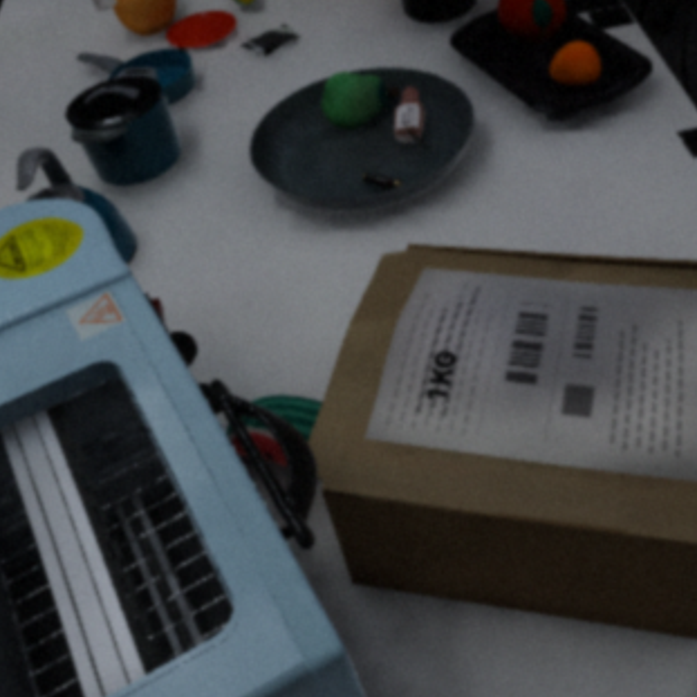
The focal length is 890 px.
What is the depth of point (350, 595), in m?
0.63
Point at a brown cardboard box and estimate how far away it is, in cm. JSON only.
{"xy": [565, 458], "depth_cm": 55.0}
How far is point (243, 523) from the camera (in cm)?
44.1
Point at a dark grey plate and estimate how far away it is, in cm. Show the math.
Position in the image: (319, 169)
Edges: (255, 169), (472, 111)
Span in the image = √((472 - 255)² + (169 - 111)²) = 225 px
True span ≈ 24.9 cm
Distance from the camera = focal length · true span / span in the image = 890 · 24.9 / 225 = 98.5 cm
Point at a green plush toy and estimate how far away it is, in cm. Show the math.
Position in the image: (364, 101)
Edges: (323, 96), (387, 107)
Span in the image = √((387 - 323)² + (107 - 96)²) = 65 px
True span ≈ 7.8 cm
Distance from the camera = focal length · true span / span in the image = 890 · 7.8 / 65 = 106.8 cm
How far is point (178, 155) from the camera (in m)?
1.05
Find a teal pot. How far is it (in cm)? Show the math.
Position in the image: (146, 137)
Edges: (90, 163), (174, 122)
Span in the image = √((174 - 90)² + (163 - 122)²) = 93 px
True span ≈ 10.7 cm
Distance from the camera = focal length · true span / span in the image = 890 · 10.7 / 93 = 102.4 cm
